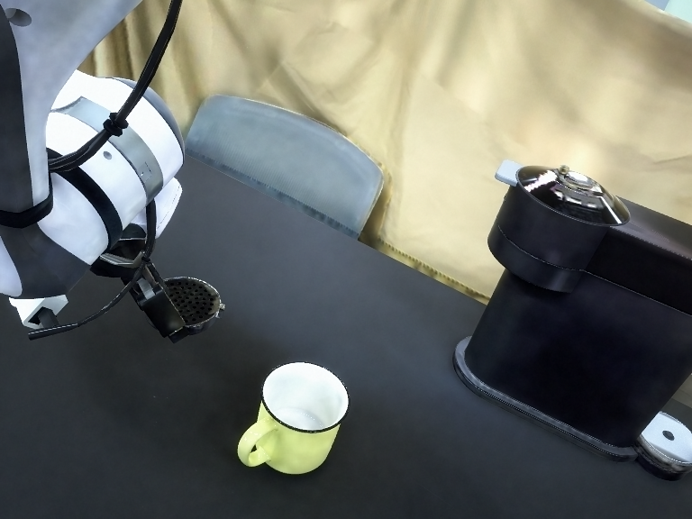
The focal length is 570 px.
- is the yellow mug @ (298, 387) nearer to camera compared to the spot at (14, 152)
- No.
- Estimate how far from the lens the black coffee machine @ (567, 358) is. Roughly is fine.
- The depth is 0.71 meters.
- Is the spot at (544, 321) nearer the camera than the spot at (398, 141) is?
- Yes.
- Tell me the distance between the camera and the spot at (329, 303). Roughly is fine.
- I'd estimate 0.87 meters.
- Let me know the depth of the spot at (450, 226). Roughly is fine.
- About 1.06 meters.
- Estimate the camera's range to the spot at (646, 76). Roughly is fine.
- 0.78 meters.
- i need the depth for the spot at (208, 8)
Roughly is fine.
- Estimated at 1.14 meters.
